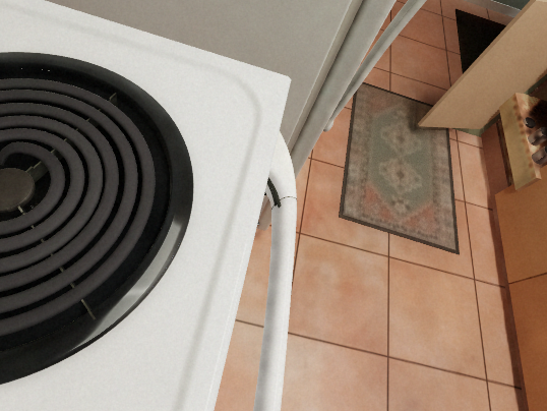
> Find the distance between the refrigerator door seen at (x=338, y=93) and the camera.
Approximately 0.603 m
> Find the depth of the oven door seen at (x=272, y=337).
Approximately 0.278 m
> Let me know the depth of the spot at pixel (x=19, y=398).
Approximately 0.172 m
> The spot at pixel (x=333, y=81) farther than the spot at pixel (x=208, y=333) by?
Approximately 0.380 m
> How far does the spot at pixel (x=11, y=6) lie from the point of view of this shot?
Approximately 0.286 m
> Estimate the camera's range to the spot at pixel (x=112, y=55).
Approximately 0.291 m
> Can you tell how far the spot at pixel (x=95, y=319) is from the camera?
Approximately 0.192 m
